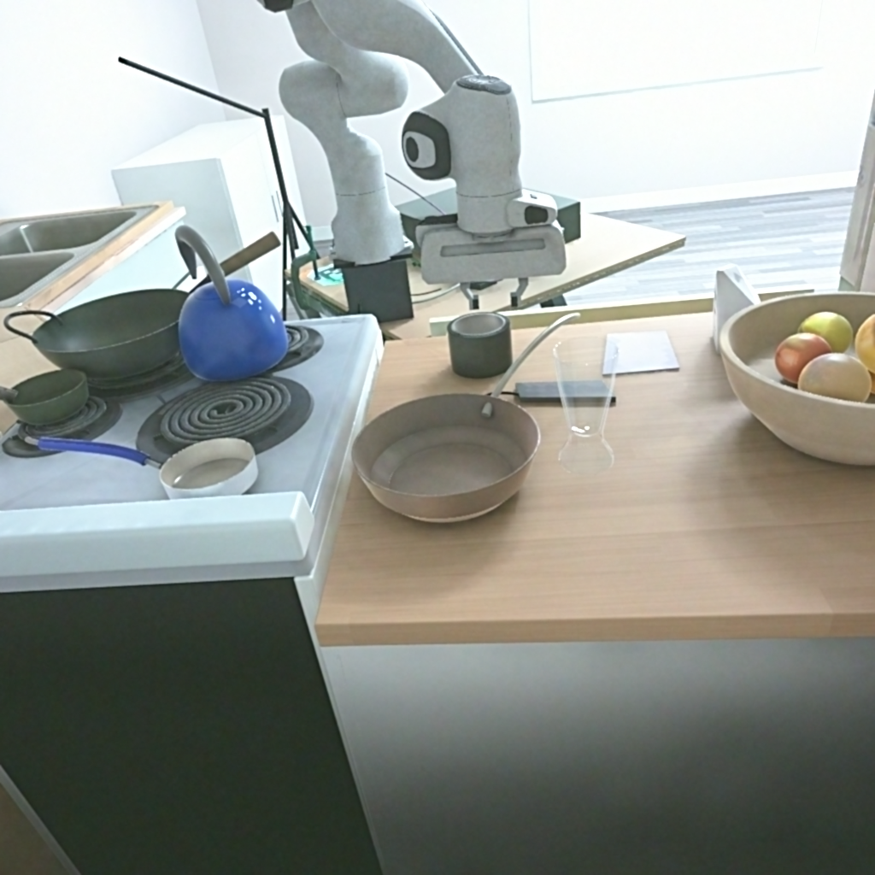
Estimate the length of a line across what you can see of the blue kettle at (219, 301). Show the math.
Physical size ~ 11.9 cm
Edge pixels: (184, 303), (271, 300)
Size in the image = sqrt((271 - 184)**2 + (303 - 300)**2) = 87 px
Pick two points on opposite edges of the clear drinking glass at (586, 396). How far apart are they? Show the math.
Physical size ~ 15.4 cm
Edge pixels: (586, 336), (586, 474)
Size in the image = 474 - 336 = 138 px
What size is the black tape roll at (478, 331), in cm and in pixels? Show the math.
Physical size ~ 9.1 cm
Edge pixels: (448, 347), (511, 343)
Size in the image = sqrt((511 - 448)**2 + (347 - 343)**2) = 63 px
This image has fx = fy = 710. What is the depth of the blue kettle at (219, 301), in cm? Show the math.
Depth = focal length * physical size / size in the image = 710 * 11.9 / 87 = 97.1 cm
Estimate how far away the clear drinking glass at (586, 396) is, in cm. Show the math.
Depth = focal length * physical size / size in the image = 710 * 15.4 / 138 = 79.2 cm
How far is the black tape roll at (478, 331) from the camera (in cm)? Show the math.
Depth = focal length * physical size / size in the image = 710 * 9.1 / 63 = 102.6 cm
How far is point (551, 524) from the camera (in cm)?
73.6
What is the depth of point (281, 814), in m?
0.938
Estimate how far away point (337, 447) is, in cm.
86.1
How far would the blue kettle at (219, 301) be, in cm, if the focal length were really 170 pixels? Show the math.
Depth = focal length * physical size / size in the image = 170 * 11.9 / 87 = 23.3 cm
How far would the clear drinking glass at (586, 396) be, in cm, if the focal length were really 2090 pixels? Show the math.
Depth = focal length * physical size / size in the image = 2090 * 15.4 / 138 = 233.2 cm
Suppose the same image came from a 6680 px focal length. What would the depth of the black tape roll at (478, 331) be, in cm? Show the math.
Depth = focal length * physical size / size in the image = 6680 * 9.1 / 63 = 964.9 cm
